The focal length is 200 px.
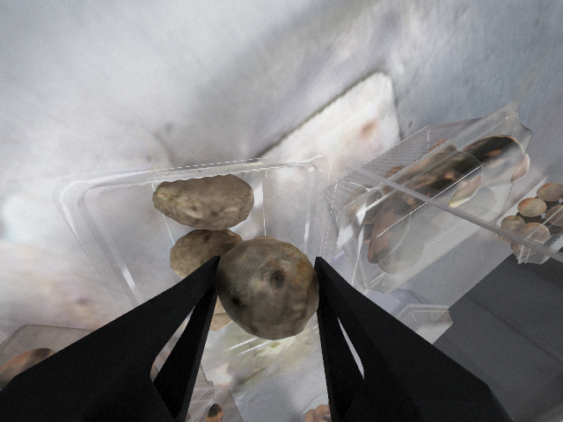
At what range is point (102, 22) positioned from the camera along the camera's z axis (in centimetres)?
9.2

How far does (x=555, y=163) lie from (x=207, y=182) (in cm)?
61.0

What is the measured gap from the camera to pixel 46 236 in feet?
0.401

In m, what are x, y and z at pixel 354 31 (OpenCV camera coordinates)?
(0.049, -0.120, 0.134)

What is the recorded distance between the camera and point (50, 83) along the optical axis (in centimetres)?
9.4

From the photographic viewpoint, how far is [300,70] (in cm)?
13.3

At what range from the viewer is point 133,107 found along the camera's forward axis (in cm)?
11.0

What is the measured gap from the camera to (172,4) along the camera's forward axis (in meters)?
0.098

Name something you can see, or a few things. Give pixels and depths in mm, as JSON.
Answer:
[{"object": "root vegetable", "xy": [270, 290], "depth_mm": 80}]

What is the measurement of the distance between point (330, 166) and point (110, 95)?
153 mm

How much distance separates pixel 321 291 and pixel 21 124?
167 millimetres

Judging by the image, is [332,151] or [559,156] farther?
[559,156]

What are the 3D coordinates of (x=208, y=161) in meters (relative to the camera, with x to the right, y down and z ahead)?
(-0.050, -0.034, 0.138)

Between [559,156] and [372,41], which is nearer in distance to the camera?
[372,41]

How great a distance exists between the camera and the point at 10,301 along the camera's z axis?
0.431 ft

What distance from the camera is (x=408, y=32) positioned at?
0.149 meters

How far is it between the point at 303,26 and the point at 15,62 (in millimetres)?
142

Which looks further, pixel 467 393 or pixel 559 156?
pixel 559 156
